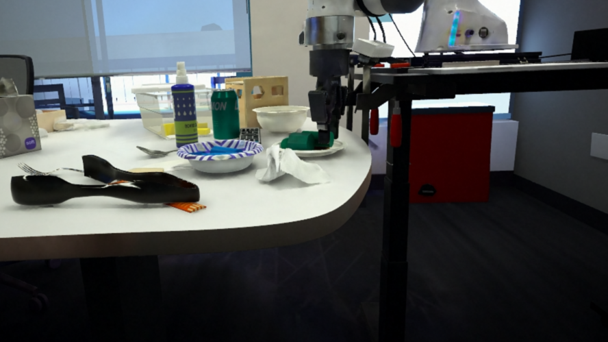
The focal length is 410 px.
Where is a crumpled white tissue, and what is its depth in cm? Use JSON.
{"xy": [294, 167], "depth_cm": 61.6}
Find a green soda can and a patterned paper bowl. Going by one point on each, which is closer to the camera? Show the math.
Green soda can: at (223, 107), depth: about 96.3 cm
Patterned paper bowl: at (231, 164), depth: about 68.4 cm
Comparison: 68.4 < 96.3
Closer to the camera: patterned paper bowl
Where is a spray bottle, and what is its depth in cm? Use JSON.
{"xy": [185, 123], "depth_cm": 91.3}
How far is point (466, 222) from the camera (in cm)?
238.3
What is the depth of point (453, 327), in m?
1.460
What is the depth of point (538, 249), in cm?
201.2
